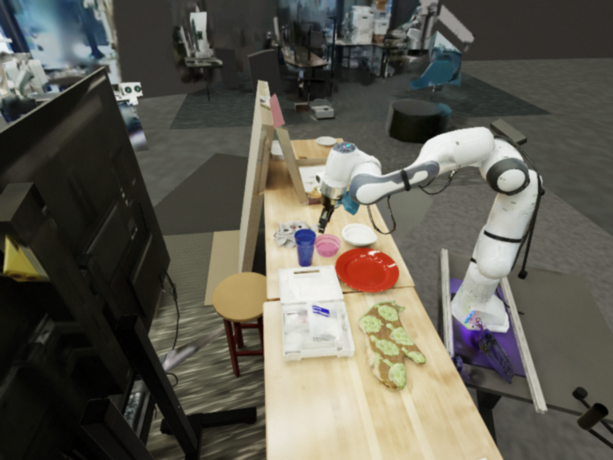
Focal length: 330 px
please estimate depth for the stool near (234, 299)
(in m) A rough figure will do. Digits only.
1.7
In this image, which is closer: the red plate near (363, 265) or the surface at (226, 309)?
red plate near (363, 265)
What's the range from the camera to the white open case near (305, 284) in m? A rough figure will do. Digits only.
1.3
which is deeper the blue cup near (303, 251) or the flat tan panel near (229, 259)
flat tan panel
Depth to the surface at (282, 249), please. (in m) A rough figure will do. Digits only.
1.5
The surface at (611, 350) — depth in m? A rough figure will do. Digits only.
1.3
Out of the surface at (579, 413) and the surface at (497, 457), which is closer in?
surface at (497, 457)
